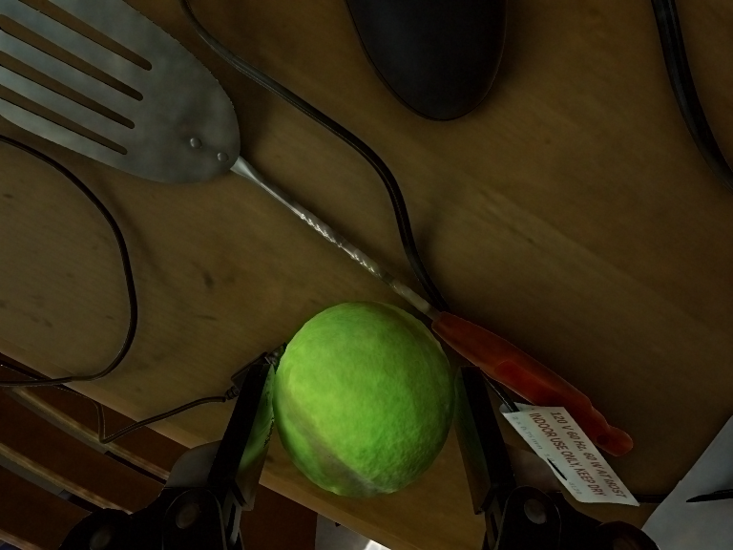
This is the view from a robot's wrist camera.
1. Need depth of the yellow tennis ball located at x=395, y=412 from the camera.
9.4 cm
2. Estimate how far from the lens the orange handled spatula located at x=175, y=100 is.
13.6 cm
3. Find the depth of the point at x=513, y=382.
15.6 cm
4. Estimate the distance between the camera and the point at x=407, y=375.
9.8 cm
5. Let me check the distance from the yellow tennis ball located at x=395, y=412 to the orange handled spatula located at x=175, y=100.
13.9 cm
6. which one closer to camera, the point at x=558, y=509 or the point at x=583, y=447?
The point at x=558, y=509
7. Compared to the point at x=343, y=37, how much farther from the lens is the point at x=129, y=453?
16.1 cm
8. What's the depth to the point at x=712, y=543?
18.3 cm
